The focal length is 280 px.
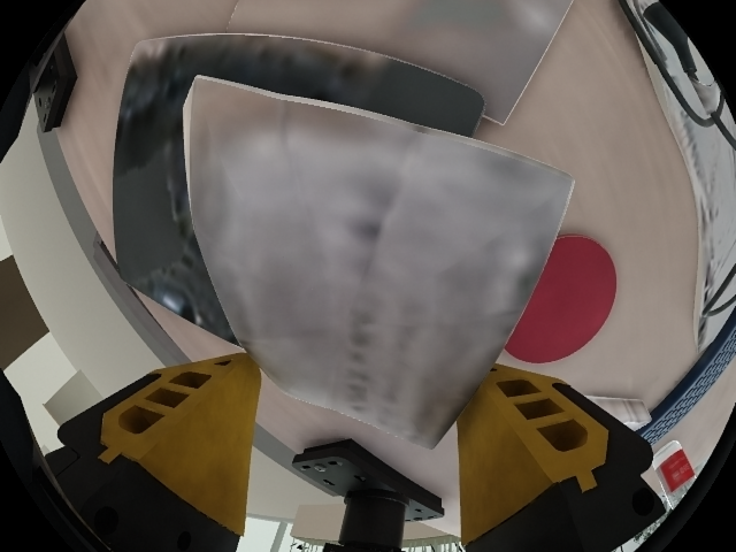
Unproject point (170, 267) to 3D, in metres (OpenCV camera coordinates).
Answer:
(-0.134, -0.006, 0.155)

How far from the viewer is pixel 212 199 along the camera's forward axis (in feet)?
0.182

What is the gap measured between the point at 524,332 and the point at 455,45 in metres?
0.158

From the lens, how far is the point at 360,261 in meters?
0.060

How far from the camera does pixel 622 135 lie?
9.1cm

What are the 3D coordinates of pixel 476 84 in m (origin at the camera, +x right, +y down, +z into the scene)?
(0.049, -0.086, 0.098)

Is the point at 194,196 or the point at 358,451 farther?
the point at 358,451

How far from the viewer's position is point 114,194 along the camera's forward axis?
0.456 ft

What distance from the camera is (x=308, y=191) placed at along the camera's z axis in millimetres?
55

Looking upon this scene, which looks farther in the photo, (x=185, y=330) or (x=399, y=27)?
(x=185, y=330)

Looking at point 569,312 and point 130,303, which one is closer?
point 569,312

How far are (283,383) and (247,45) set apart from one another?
0.152 metres

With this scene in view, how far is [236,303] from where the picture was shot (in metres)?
0.066

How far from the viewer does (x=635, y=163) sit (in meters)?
0.095

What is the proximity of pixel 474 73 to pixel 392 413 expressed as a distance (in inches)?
5.58

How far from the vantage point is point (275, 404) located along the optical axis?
0.212 metres

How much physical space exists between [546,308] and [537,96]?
115 millimetres
